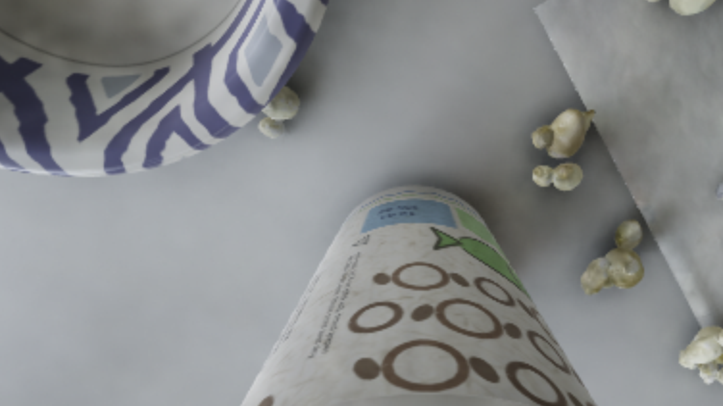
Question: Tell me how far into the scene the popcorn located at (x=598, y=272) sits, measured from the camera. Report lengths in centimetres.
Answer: Close to 16.6 cm.

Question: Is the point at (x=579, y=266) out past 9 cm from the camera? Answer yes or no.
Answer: yes

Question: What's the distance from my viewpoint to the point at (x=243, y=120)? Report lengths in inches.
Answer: 5.3 in.

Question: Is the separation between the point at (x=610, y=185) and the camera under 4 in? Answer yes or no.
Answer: no

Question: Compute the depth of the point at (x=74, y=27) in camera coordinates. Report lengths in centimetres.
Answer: Its depth is about 16.3 cm.

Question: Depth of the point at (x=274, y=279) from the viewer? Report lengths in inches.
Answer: Estimated at 7.7 in.

